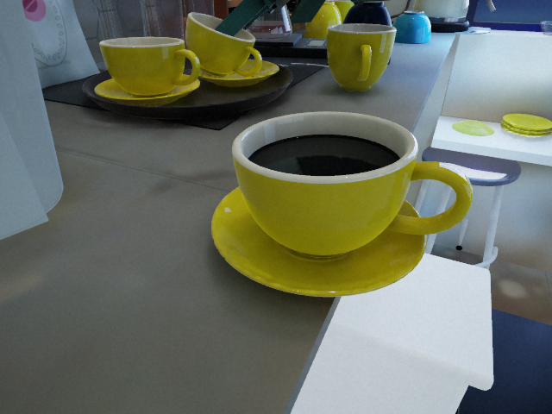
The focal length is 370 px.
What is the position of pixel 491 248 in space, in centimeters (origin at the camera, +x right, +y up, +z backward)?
(71.7, -13.9, -122.0)

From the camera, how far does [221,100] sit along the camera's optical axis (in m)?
0.459

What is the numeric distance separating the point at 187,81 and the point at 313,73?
0.833 ft

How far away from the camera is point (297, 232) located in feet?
0.565

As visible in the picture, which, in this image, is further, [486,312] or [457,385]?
[486,312]

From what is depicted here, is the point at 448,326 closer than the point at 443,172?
No

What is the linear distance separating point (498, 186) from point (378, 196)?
115.6 centimetres

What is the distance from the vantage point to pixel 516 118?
3.851 ft

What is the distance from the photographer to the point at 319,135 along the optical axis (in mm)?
234

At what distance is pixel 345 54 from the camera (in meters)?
0.474

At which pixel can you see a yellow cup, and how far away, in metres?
(221, 55), 0.482 metres

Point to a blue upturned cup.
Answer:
(419,29)

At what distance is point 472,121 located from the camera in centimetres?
120.2

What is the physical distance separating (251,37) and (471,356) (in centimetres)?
49.3

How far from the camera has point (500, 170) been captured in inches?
45.37

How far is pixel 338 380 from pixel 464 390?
0.160 metres

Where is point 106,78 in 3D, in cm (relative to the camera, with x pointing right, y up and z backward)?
(-24.4, 18.4, -52.7)

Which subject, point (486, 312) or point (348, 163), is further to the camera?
point (486, 312)

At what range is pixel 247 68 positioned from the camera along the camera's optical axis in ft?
1.858
